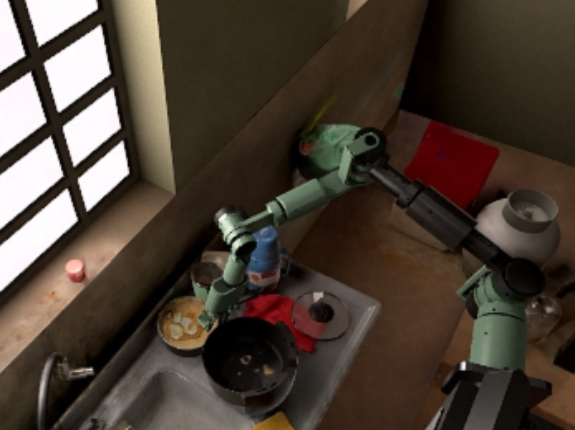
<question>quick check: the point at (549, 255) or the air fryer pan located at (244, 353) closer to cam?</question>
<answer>air fryer pan located at (244, 353)</answer>
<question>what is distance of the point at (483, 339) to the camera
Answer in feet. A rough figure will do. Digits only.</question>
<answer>3</answer>
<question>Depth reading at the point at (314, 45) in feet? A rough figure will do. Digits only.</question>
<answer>6</answer>
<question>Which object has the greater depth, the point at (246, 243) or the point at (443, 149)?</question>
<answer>point at (443, 149)</answer>
